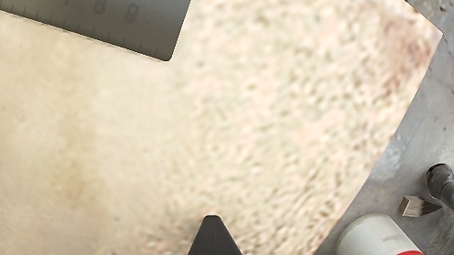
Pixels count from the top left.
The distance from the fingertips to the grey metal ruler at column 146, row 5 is 7 cm.
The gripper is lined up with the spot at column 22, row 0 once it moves 6 cm to the left and 8 cm up.
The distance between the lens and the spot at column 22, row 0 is 8 cm.
